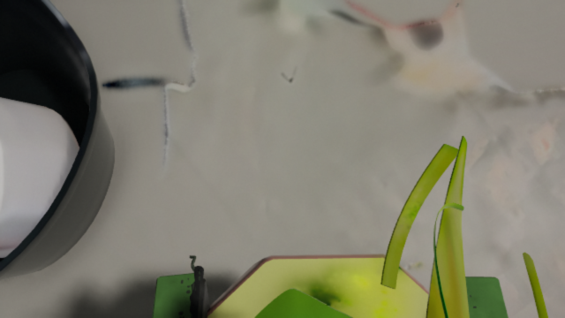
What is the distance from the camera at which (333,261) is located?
0.359 feet

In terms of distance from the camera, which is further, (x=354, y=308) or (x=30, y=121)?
(x=30, y=121)

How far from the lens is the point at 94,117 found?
7.19 inches

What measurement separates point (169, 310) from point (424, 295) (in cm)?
4.3

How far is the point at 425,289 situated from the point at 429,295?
0.066 meters

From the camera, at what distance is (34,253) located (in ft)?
0.669

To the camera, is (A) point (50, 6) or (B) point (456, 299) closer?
(B) point (456, 299)

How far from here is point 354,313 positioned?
108 mm

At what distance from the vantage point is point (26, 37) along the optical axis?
0.225 metres

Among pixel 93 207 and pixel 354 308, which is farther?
pixel 93 207

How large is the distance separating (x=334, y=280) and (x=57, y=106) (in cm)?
17.8

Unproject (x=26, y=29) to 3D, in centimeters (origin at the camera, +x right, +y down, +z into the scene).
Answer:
(-8.8, -4.4, 21.8)

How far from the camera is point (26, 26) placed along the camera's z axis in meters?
0.215

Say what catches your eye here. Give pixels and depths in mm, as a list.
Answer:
- small potted plant (270,292): 108 mm

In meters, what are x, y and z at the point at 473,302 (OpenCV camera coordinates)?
(0.031, 0.023, 0.102)

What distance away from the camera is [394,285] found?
2.55 inches

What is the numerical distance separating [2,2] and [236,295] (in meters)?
0.146

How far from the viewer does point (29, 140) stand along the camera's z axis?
0.218 metres
